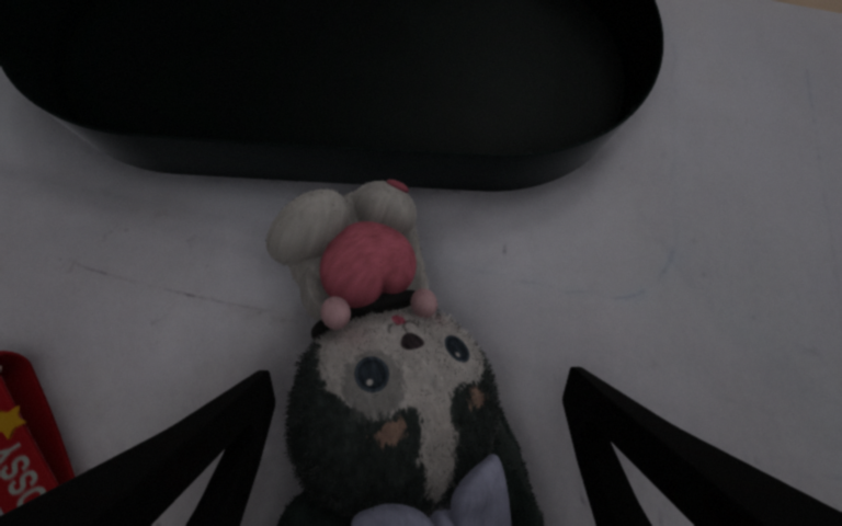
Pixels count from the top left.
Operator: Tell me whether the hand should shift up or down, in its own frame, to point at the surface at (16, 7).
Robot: Up
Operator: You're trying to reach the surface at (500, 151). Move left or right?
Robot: Right
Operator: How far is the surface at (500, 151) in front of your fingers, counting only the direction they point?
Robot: Around 100 mm
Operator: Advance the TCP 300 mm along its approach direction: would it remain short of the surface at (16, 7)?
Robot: No
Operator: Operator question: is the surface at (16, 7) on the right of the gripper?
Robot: No
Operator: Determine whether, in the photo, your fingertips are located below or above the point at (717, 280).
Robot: Below
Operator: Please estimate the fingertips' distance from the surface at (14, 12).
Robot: Around 245 mm
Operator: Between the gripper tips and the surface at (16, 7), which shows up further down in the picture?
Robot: The gripper tips
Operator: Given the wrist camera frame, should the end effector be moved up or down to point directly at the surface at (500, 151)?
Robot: Up
